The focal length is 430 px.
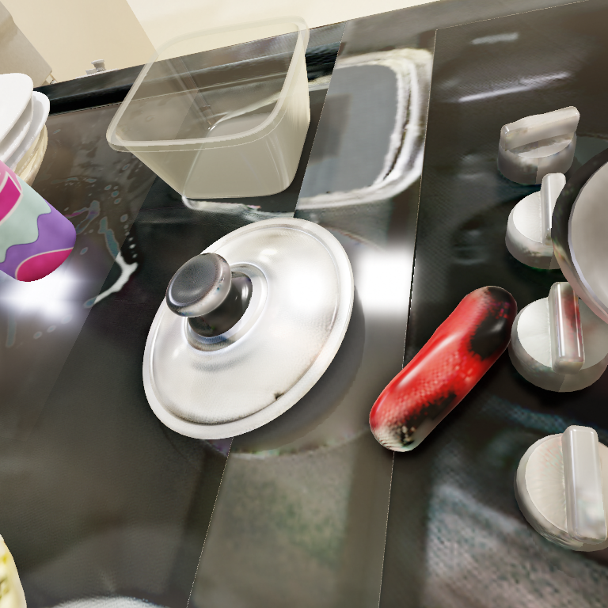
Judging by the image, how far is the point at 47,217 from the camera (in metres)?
0.368

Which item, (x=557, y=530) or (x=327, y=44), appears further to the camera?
(x=327, y=44)

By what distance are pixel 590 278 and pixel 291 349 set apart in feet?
0.443

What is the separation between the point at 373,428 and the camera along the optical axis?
0.634 feet

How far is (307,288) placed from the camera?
0.788 feet

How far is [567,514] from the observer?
0.152 meters

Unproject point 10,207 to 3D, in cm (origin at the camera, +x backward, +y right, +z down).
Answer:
(-33.8, -22.9, -7.5)

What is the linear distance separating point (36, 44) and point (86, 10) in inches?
14.60

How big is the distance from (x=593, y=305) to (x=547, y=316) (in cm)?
3.1

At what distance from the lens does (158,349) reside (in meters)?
0.283

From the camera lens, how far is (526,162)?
0.240 metres

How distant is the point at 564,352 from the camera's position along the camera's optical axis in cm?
17.0

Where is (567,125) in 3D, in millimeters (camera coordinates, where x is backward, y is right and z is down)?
(-234, 142, -97)

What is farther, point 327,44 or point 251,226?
point 327,44

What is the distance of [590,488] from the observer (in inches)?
5.76

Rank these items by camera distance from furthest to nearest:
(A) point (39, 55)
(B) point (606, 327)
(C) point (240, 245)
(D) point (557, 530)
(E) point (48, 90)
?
(A) point (39, 55) > (E) point (48, 90) > (C) point (240, 245) > (B) point (606, 327) > (D) point (557, 530)

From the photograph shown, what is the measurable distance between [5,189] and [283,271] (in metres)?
0.243
